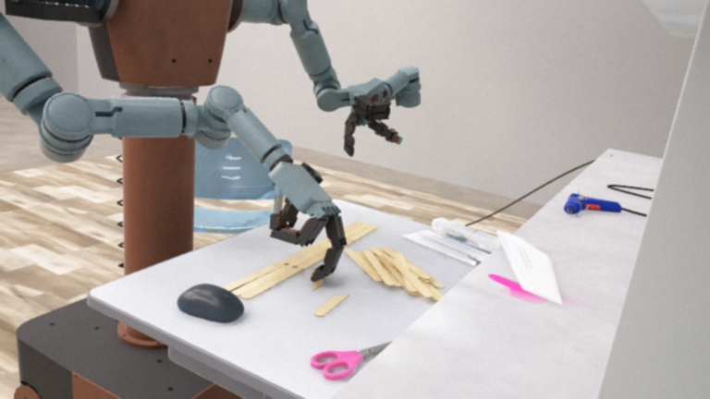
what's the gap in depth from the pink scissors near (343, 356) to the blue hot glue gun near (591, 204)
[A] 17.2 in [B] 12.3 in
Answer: A
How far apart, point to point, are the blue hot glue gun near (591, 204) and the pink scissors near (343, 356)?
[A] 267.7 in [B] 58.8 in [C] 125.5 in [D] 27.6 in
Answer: D
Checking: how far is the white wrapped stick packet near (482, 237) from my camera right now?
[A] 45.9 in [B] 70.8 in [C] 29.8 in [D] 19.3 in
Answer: A
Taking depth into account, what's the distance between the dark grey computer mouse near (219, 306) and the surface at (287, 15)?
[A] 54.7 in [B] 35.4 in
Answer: B
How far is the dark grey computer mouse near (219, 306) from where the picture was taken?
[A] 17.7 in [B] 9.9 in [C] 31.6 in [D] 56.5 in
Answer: C
